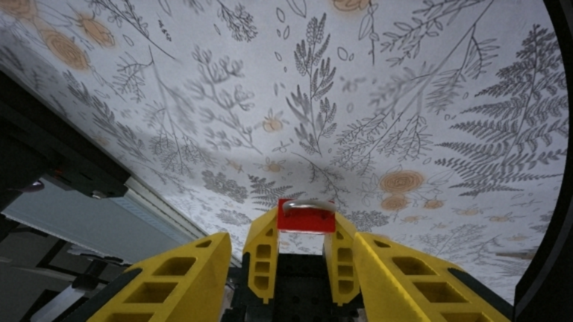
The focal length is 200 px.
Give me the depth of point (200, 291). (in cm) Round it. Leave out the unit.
7
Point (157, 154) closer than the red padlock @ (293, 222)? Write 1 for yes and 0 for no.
0
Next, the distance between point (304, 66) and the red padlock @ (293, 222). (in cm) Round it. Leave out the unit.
10
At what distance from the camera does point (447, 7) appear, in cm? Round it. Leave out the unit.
10
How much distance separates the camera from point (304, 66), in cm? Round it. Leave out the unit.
13
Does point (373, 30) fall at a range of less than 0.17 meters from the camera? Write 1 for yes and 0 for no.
1
